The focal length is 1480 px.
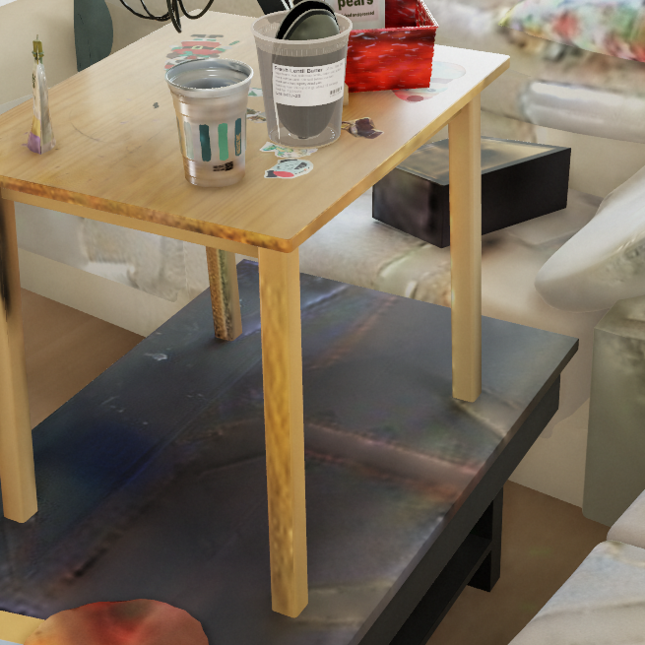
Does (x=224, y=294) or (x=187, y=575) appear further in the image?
(x=224, y=294)

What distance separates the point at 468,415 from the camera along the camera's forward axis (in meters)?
2.203

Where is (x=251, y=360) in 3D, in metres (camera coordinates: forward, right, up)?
(2.350, -0.112, -0.061)

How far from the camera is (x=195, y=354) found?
7.783ft

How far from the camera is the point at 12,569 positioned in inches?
75.61

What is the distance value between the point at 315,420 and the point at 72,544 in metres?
0.424

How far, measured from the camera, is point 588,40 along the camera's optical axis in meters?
2.946

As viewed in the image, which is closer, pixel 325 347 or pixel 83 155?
pixel 83 155

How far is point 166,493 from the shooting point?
2.053 metres

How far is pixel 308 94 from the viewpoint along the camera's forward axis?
1.691m

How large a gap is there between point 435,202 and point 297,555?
1084 mm

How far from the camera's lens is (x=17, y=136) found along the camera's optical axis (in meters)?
1.794

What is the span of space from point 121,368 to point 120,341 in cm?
85.9

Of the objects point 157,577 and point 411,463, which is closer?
point 157,577

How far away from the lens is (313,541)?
1.957 meters

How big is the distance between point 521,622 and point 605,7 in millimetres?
1244

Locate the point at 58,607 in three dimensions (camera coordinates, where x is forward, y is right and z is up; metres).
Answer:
(1.856, -0.329, -0.355)
